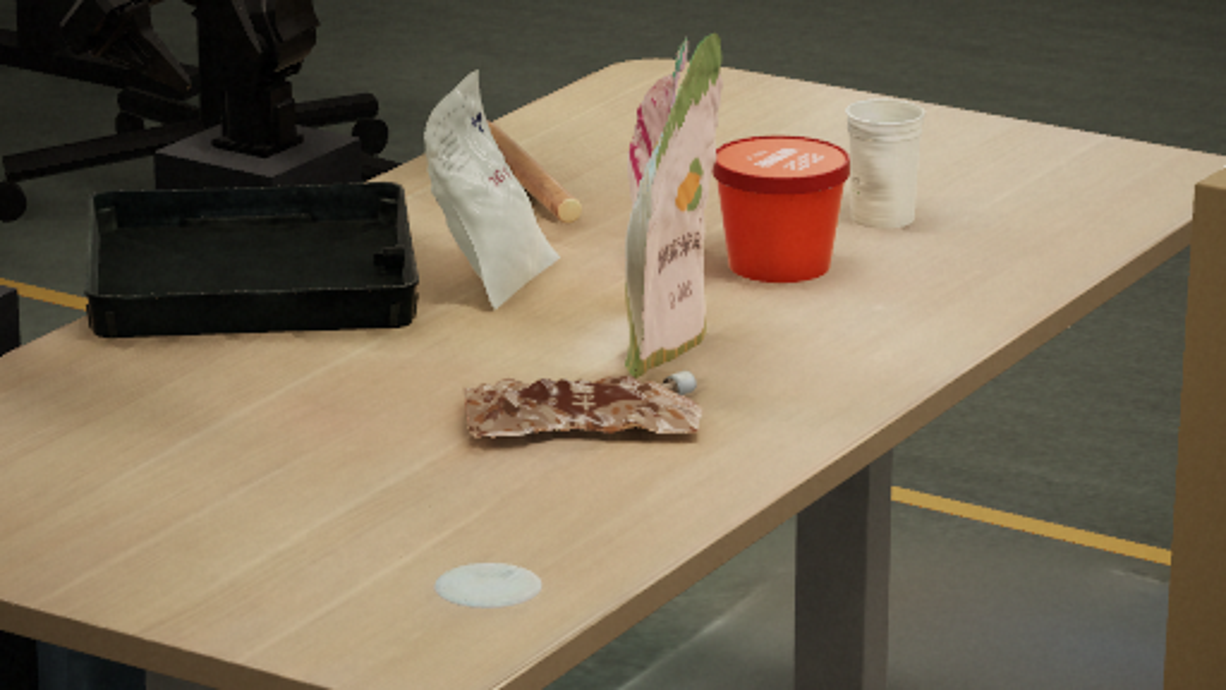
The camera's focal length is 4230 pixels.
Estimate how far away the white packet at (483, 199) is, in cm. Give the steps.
Physical size: about 17.3 cm
Opposite edges: (441, 100), (521, 285)
Size in the image = sqrt((521 - 441)^2 + (285 - 100)^2) = 202 px
Distance = focal length * physical size / size in the image = 4230 * 17.3 / 202 = 362.3 cm
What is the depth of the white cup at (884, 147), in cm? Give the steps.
Physical size: about 11.9 cm
Opposite edges: (884, 98), (884, 227)
Size in the image = 227 - 98 = 129 px
Distance = focal length * physical size / size in the image = 4230 * 11.9 / 129 = 390.2 cm
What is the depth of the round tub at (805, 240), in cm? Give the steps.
Physical size: about 9.7 cm
Opposite edges: (723, 230), (835, 233)
Size in the image = sqrt((835 - 723)^2 + (233 - 230)^2) = 112 px
Distance = focal length * physical size / size in the image = 4230 * 9.7 / 112 = 366.3 cm
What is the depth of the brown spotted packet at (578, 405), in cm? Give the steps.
Physical size: about 18.4 cm
Opposite edges: (464, 407), (696, 404)
Size in the image = sqrt((696 - 464)^2 + (407 - 404)^2) = 232 px
Distance = focal length * physical size / size in the image = 4230 * 18.4 / 232 = 335.5 cm
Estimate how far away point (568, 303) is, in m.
3.603
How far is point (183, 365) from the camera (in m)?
3.465
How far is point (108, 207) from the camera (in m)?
3.761
